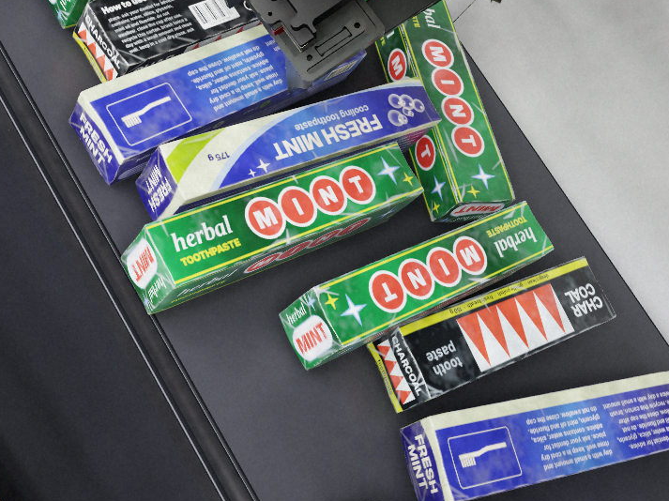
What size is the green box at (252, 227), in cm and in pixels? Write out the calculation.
True size ≈ 18.7 cm
Edge pixels: (128, 277), (408, 166)
Apparent size = sqrt((408 - 128)^2 + (277 - 166)^2) = 301 px
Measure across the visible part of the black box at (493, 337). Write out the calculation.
True size ≈ 4.5 cm
Edge pixels: (475, 296), (506, 365)
Apparent size = sqrt((506 - 475)^2 + (365 - 296)^2) = 76 px
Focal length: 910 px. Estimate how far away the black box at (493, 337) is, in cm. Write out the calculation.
Distance = focal length * true size / apparent size = 910 * 4.5 / 76 = 53.9 cm
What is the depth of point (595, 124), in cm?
67.5
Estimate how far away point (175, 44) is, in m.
0.553
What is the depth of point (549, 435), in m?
0.541
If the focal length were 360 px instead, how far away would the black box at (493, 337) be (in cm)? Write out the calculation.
Distance = focal length * true size / apparent size = 360 * 4.5 / 76 = 21.3 cm
